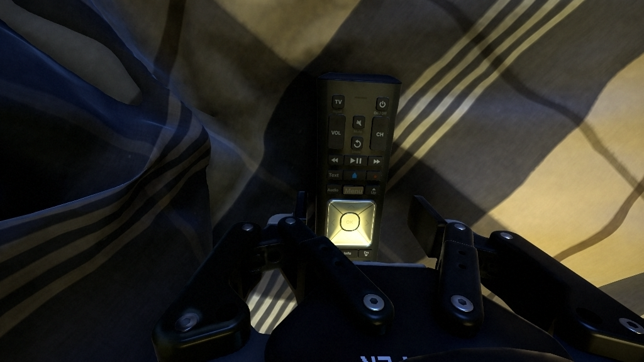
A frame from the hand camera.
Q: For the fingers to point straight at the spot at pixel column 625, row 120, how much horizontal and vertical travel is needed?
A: 17.3 cm to the right and 5.1 cm up should do it.
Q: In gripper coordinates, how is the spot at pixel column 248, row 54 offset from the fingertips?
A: Looks like 6.5 cm to the left, 8.9 cm up and 0.8 cm forward.
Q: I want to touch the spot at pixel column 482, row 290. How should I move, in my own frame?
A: Head 10.7 cm to the right, 8.4 cm down and 0.6 cm forward.
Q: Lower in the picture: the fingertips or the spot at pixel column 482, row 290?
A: In the picture, the spot at pixel column 482, row 290 appears lower than the fingertips.
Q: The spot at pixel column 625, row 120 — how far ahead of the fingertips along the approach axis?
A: Around 1.0 cm forward.
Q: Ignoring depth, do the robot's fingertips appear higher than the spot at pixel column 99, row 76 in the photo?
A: No.
